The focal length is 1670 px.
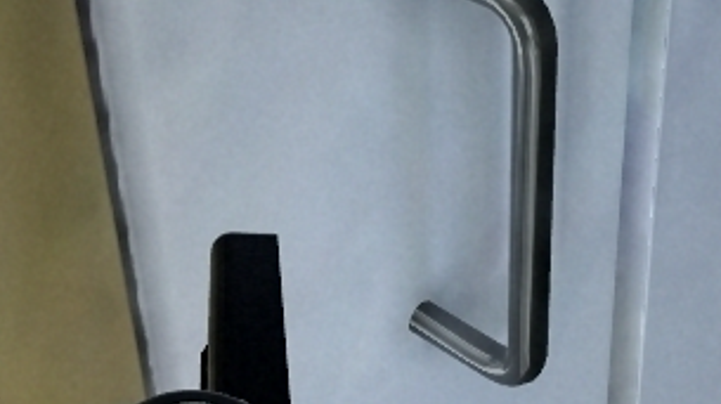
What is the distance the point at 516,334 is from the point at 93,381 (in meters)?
0.098

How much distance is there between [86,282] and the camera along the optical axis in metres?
0.293

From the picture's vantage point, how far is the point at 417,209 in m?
0.369

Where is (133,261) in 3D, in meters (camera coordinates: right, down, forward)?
(-0.042, 0.011, 0.306)

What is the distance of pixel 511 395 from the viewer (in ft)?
1.445

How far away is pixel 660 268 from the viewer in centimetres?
45.7

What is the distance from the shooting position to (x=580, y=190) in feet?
1.380

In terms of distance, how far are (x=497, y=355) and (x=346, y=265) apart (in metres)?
0.042

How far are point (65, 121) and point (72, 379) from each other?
0.176 feet

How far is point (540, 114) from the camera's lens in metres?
0.322

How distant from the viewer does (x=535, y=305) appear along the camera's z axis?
0.353m

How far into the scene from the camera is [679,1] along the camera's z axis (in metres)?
0.402

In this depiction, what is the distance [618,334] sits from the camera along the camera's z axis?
474 mm

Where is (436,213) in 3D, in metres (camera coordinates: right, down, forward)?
(0.017, 0.003, 0.376)

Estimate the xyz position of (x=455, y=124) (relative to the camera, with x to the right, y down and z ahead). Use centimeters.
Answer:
(2.0, -1.7, 36.6)

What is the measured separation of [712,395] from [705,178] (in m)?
0.096

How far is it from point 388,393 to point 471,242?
4.0 cm
